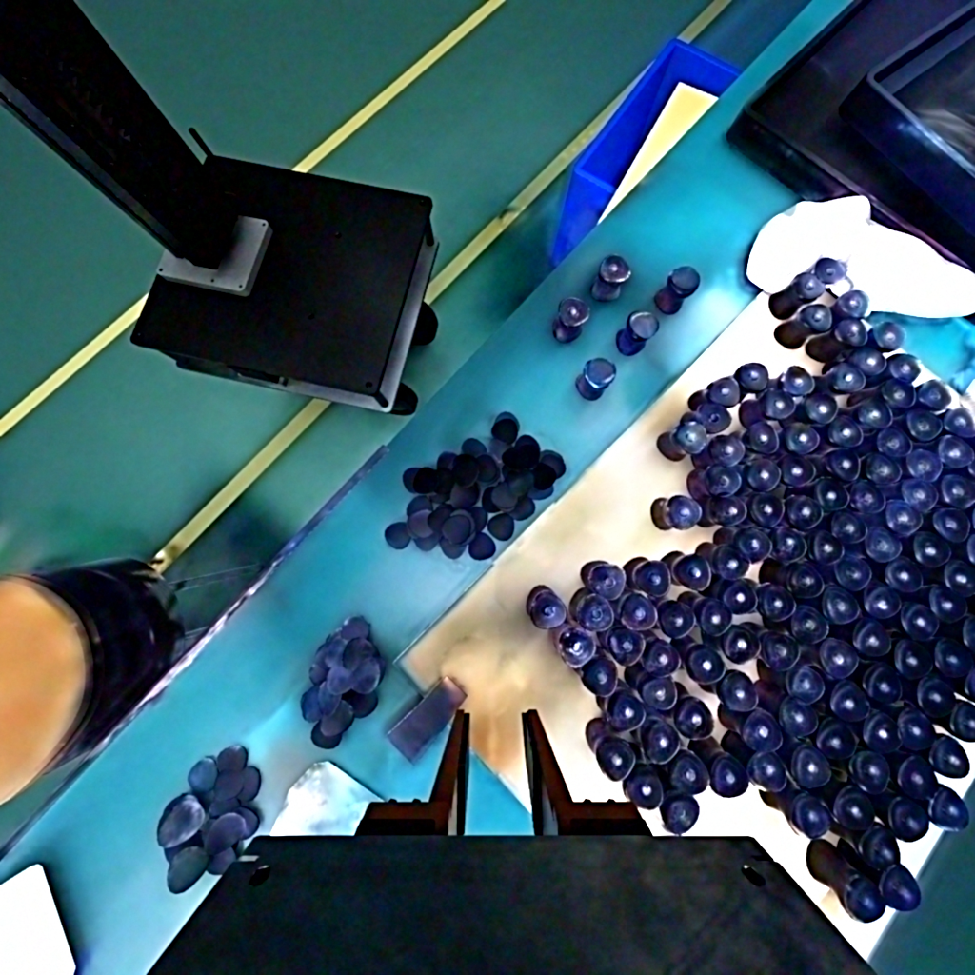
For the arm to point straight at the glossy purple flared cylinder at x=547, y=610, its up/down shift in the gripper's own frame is 6 centimetres up.
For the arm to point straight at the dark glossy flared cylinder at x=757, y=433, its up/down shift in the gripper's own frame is 17 centimetres up.
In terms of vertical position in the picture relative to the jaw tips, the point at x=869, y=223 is further up.
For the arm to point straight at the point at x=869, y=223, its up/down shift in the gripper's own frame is 34 centimetres up.
